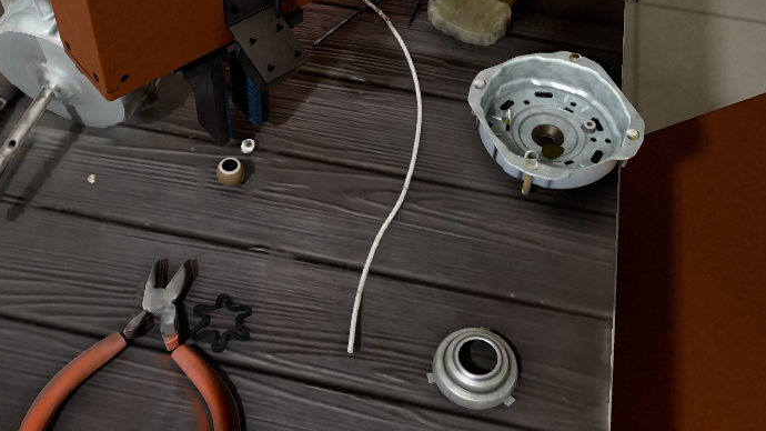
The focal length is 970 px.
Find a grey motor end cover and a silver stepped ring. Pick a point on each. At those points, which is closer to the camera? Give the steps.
Grey motor end cover: at (601, 90), depth ≈ 58.1 cm
Silver stepped ring: at (489, 390), depth ≈ 46.0 cm
Compare the depths: 46.0 < 58.1
Answer: silver stepped ring
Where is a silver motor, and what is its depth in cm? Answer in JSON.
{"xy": [46, 69], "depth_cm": 52.3}
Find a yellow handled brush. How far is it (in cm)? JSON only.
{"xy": [464, 19], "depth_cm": 63.3}
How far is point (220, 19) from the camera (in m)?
0.462
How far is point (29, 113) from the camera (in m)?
0.521
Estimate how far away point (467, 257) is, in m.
0.521
